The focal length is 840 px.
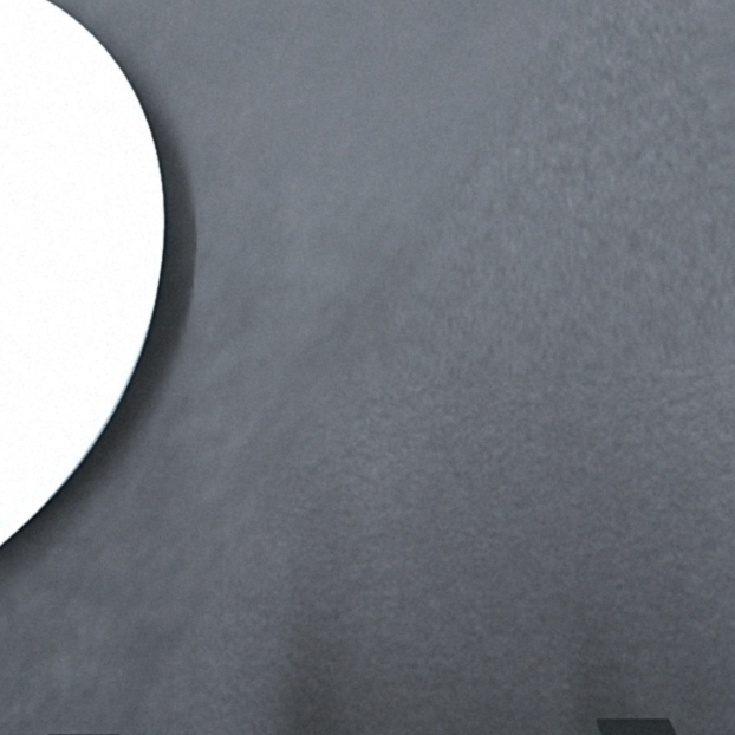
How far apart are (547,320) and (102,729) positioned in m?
0.149

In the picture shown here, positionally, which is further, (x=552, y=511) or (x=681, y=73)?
(x=681, y=73)

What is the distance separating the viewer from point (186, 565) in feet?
0.699

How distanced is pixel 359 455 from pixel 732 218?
0.373 feet

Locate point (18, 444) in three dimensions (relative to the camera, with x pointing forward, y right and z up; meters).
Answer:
(0.224, -0.093, -0.021)

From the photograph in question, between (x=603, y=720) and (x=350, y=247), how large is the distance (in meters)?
0.155

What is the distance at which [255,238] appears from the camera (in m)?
0.234

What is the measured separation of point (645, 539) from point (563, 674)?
3.7 centimetres

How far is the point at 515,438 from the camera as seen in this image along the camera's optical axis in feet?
0.687

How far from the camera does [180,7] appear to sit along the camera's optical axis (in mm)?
259

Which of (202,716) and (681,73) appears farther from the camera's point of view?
(681,73)

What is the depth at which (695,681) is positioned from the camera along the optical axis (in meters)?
0.190

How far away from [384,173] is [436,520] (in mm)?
96

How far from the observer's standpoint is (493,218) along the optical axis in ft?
0.740

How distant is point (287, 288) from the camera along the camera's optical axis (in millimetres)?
229

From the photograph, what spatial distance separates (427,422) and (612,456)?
0.151 ft

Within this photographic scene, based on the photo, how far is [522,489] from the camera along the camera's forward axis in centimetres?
20.6

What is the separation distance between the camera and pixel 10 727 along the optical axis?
209 millimetres

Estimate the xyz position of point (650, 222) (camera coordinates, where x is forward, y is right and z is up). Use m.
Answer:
(0.219, 0.074, 0.038)

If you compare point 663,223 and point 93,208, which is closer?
point 663,223

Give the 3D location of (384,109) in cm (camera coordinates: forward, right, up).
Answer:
(23.9, 0.5, 7.4)

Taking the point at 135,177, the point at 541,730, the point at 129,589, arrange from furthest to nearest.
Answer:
the point at 135,177
the point at 129,589
the point at 541,730

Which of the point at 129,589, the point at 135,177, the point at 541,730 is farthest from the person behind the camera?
the point at 135,177
